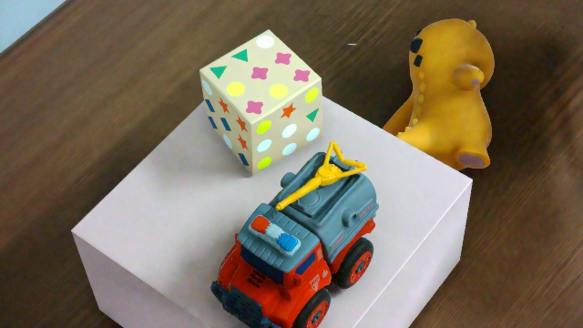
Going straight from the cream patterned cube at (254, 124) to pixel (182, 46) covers 27.3cm.
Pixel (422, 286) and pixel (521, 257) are 9.7cm apart.
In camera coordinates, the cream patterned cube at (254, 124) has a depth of 64.8cm.
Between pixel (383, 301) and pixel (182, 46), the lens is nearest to pixel (383, 301).
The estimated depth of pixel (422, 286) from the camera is 71.2cm.
